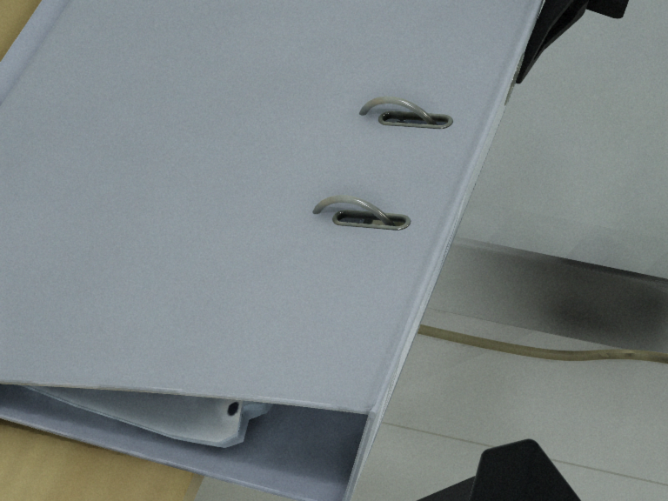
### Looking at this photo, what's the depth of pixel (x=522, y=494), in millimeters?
710 mm.

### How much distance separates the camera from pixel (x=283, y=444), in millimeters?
1024 mm.

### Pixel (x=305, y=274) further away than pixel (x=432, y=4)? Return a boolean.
False

